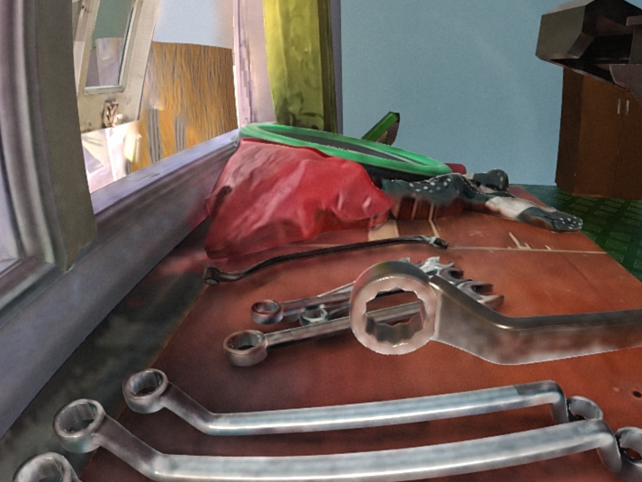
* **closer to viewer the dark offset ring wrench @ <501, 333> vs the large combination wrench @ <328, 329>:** the dark offset ring wrench
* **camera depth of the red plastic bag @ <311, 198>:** 362 mm
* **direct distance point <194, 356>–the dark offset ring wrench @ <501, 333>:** 170 mm
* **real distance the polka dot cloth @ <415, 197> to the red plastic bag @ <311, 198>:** 109 mm
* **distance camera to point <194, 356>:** 215 mm
